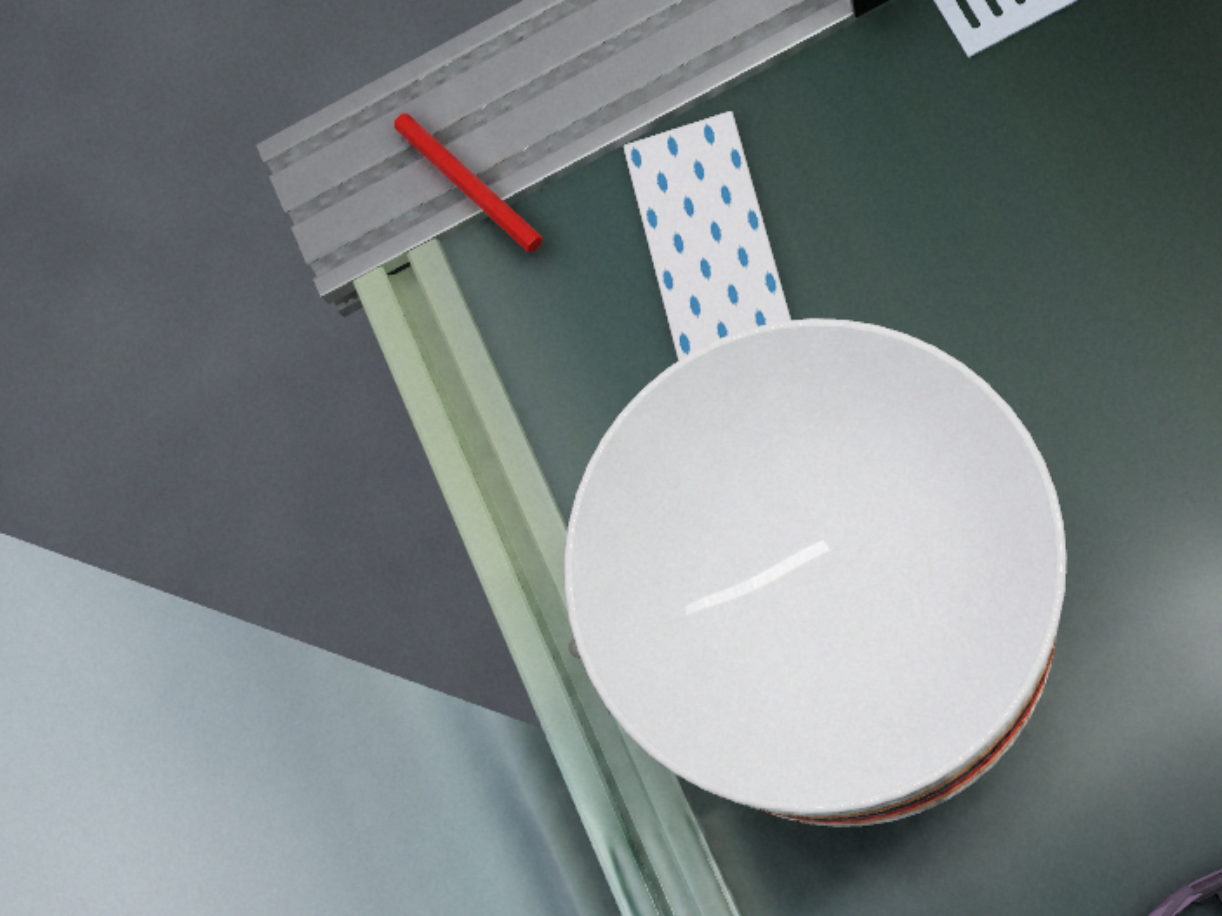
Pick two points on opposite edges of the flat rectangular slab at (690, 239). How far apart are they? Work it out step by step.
Real span ≈ 5.2 cm
Endpoints: (650, 251), (762, 219)
Apparent span = √((762 − 650)² + (251 − 219)²) = 116 px
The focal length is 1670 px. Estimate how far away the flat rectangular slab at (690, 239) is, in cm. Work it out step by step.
Distance = focal length × real span ÷ apparent span = 1670 × 5.2 ÷ 116 = 74.9 cm
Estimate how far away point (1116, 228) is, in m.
0.711
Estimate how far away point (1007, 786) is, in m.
0.664
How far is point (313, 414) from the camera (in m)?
1.610
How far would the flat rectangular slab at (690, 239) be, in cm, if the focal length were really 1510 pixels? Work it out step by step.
Distance = focal length × real span ÷ apparent span = 1510 × 5.2 ÷ 116 = 67.7 cm
